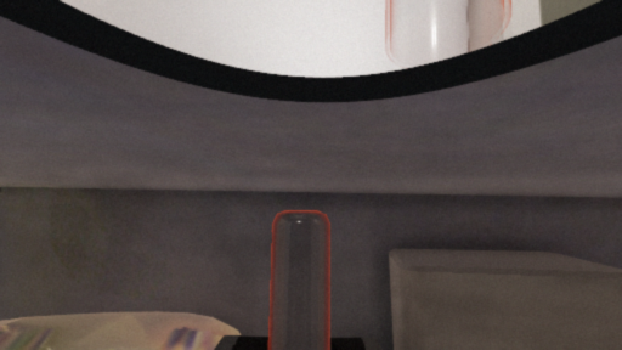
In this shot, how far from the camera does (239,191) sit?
106mm

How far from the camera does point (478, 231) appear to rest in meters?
0.089

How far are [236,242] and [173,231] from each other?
0.032 meters

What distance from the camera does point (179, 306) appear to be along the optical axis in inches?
4.09

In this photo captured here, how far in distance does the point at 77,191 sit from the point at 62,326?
8.0 centimetres

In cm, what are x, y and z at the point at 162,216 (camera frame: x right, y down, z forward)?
(-7.1, 2.0, 11.1)

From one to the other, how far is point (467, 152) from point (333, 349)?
6.8 cm

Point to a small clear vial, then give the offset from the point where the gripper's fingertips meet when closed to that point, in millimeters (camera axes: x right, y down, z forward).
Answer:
(311,281), offset (4, -32, -15)

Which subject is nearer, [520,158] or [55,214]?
[520,158]

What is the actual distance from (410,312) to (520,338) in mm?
26

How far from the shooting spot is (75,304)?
11.2 centimetres

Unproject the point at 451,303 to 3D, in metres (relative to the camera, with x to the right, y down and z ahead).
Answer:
(0.037, 0.033, 0.060)

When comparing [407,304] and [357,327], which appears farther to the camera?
[357,327]

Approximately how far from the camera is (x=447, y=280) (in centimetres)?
6.1

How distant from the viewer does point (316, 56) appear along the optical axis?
0.080m

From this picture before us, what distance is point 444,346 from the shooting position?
59 mm

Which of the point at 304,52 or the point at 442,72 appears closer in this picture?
the point at 442,72

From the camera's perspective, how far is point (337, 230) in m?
0.097
